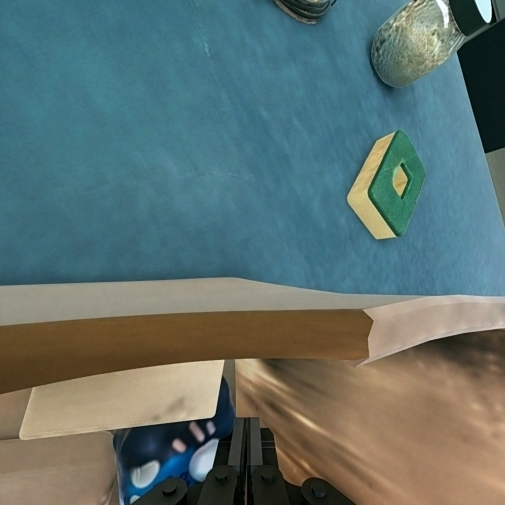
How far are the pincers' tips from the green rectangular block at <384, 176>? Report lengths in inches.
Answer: 10.2 inches
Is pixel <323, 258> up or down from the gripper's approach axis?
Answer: up
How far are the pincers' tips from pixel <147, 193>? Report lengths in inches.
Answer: 6.2 inches
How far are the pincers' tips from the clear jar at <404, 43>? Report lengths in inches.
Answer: 15.6 inches
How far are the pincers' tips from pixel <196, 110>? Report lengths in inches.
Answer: 8.5 inches
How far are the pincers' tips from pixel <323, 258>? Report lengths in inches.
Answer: 6.4 inches
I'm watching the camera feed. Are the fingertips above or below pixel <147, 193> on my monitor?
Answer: below
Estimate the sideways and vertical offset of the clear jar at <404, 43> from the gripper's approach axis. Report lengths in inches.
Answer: right by 6.7 inches, up by 13.5 inches
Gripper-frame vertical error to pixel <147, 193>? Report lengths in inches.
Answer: up by 5.6 inches
